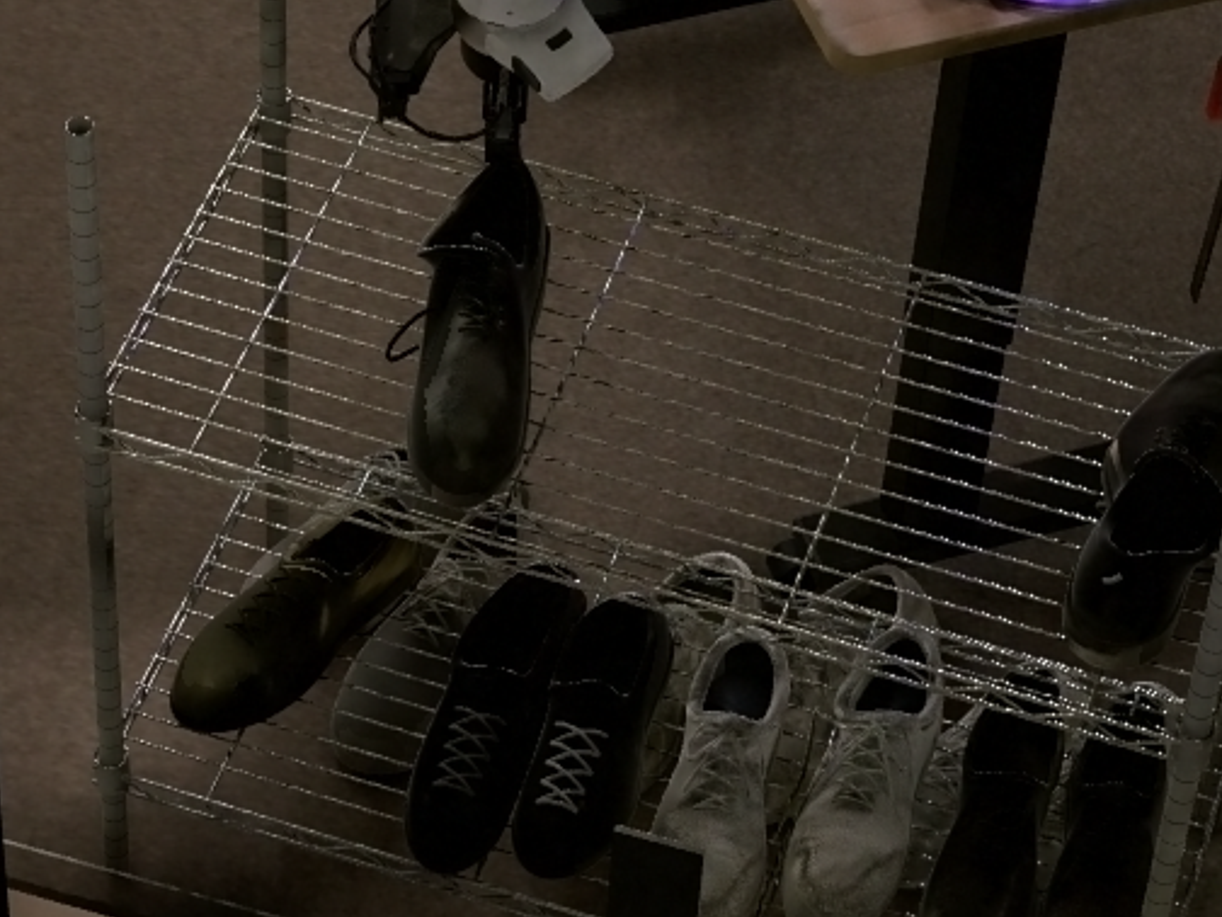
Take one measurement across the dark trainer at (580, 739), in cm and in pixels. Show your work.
Real span ≈ 9.4 cm
Endpoints: (543, 729), (644, 757)
Span in pixels = sqrt((644 - 543)^2 + (757 - 729)^2) = 105 px
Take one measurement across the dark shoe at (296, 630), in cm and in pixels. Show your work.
Real span ≈ 9.9 cm
Endpoints: (251, 584), (329, 663)
Span in pixels = sqrt((329 - 251)^2 + (663 - 584)^2) = 111 px
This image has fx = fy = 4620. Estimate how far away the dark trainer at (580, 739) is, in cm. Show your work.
Depth = focal length * real span / span in pixels = 4620 * 9.4 / 105 = 413.6 cm
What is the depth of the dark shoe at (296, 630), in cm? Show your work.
Depth = focal length * real span / span in pixels = 4620 * 9.9 / 111 = 412.1 cm
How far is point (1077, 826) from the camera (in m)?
3.854
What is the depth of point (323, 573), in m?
3.939
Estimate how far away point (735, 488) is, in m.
4.378
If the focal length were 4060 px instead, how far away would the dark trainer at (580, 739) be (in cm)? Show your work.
Depth = focal length * real span / span in pixels = 4060 * 9.4 / 105 = 363.5 cm
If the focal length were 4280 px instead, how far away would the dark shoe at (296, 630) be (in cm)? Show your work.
Depth = focal length * real span / span in pixels = 4280 * 9.9 / 111 = 381.7 cm
